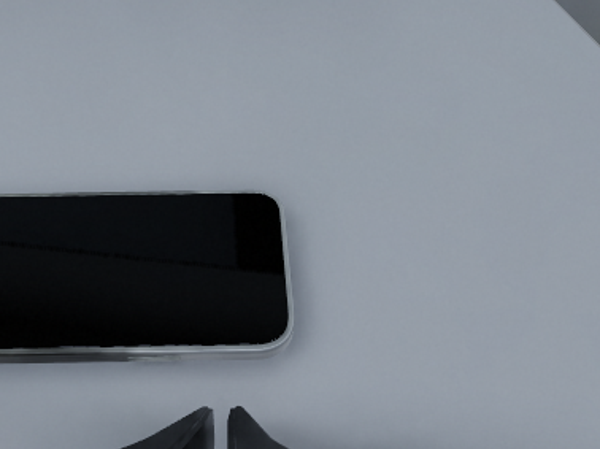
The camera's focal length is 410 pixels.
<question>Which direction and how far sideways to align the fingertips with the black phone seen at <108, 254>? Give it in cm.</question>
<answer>4.7 to the left</answer>
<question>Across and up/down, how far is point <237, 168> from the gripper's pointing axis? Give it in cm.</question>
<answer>0.1 to the right and 2.2 up</answer>
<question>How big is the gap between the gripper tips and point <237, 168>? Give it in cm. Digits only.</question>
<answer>13.1</answer>
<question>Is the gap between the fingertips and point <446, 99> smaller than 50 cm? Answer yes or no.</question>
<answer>Yes</answer>
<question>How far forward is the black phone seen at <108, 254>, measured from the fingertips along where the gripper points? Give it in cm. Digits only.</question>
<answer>7.1</answer>
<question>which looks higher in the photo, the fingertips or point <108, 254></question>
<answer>Point <108, 254></answer>
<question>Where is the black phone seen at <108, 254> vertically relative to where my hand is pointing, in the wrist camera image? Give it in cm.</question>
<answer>0.5 up</answer>
